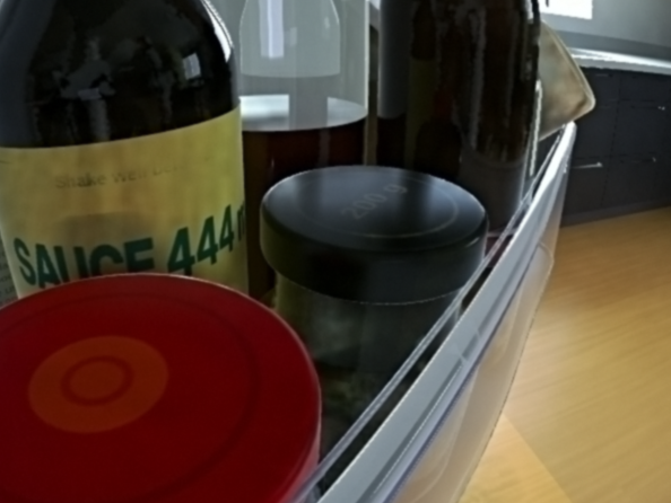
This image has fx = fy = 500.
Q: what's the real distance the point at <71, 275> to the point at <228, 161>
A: 4.2 cm.
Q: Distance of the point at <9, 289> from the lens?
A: 13.0 cm.
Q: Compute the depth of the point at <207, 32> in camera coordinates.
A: 9.3 cm.
